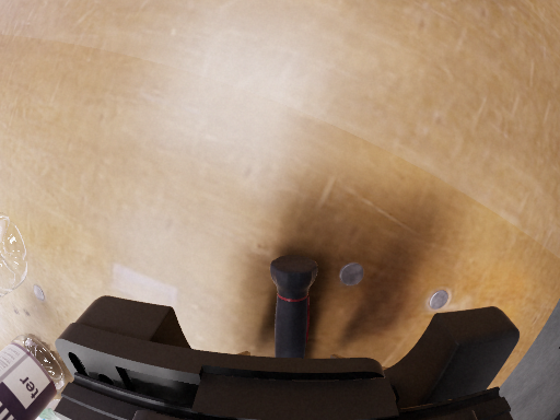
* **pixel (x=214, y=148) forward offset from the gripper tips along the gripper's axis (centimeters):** 2.7
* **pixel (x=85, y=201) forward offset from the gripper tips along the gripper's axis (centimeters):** 2.2
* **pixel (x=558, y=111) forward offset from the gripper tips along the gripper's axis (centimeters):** 3.5
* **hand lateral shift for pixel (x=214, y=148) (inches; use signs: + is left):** 1.5
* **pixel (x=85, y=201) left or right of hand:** left
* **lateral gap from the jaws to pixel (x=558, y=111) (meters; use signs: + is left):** -0.188
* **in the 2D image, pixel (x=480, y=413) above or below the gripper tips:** below
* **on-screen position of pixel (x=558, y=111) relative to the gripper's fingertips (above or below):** above
